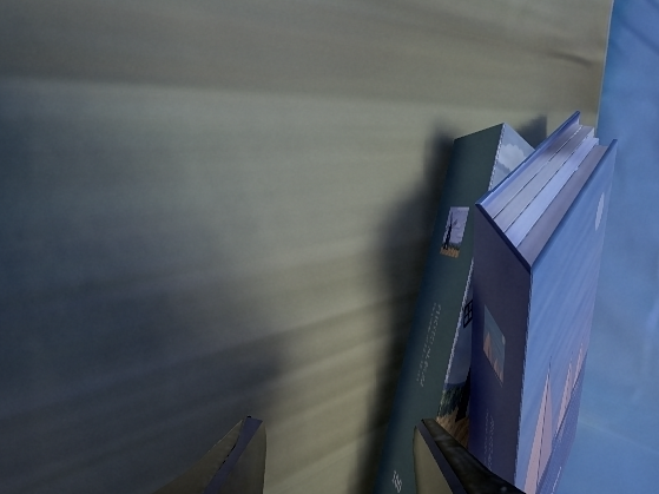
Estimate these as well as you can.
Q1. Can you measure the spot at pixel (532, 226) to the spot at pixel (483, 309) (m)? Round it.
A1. approx. 0.03 metres

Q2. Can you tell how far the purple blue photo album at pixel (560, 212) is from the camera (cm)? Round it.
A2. approx. 19 centimetres

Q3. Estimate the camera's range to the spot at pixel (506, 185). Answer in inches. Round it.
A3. approx. 8 inches

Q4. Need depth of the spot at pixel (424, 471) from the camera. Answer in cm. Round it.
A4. approx. 12 centimetres

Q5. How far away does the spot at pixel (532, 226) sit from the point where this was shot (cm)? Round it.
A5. approx. 18 centimetres

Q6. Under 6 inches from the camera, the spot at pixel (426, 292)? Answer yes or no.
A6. no

